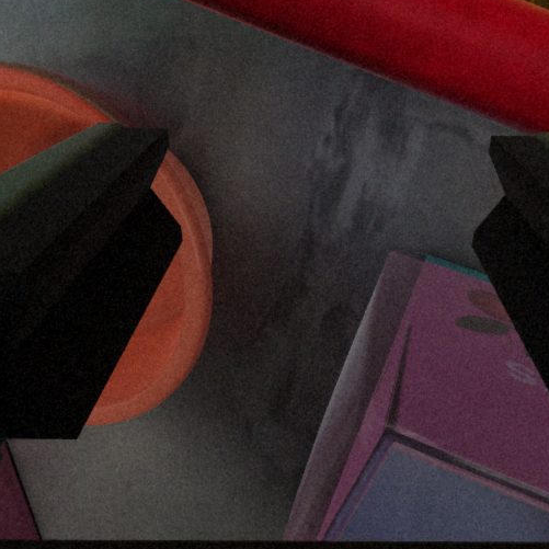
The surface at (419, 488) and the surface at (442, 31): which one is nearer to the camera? The surface at (442, 31).
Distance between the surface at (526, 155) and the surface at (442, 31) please It's about 1.9 inches.
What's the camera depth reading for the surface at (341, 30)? It's about 4.7 inches away.
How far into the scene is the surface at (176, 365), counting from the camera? Its depth is about 15.5 inches.
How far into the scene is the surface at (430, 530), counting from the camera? Close to 15.7 inches.
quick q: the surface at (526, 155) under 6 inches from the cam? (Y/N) Y
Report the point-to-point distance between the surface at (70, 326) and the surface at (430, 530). Approximately 16.4 inches.
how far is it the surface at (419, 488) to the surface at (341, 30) That's roughly 16.4 inches.
